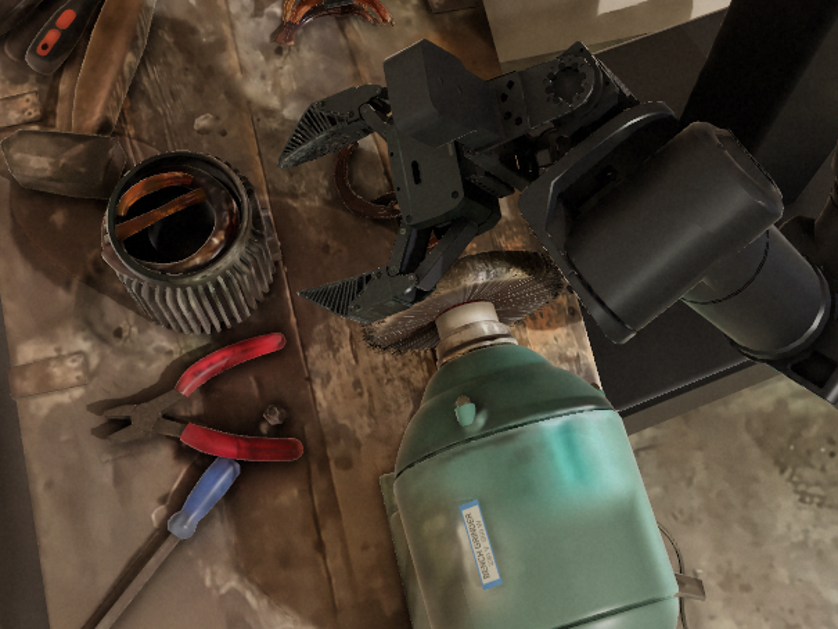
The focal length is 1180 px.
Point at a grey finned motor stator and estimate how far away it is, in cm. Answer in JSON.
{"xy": [200, 284], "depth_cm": 99.3}
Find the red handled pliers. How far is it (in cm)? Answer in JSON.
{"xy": [245, 449], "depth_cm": 103.0}
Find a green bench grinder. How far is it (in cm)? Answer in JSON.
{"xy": [543, 550], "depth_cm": 80.6}
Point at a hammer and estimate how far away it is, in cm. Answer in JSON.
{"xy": [76, 171], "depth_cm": 108.7}
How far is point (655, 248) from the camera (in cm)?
66.9
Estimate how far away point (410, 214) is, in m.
0.752
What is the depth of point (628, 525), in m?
0.834
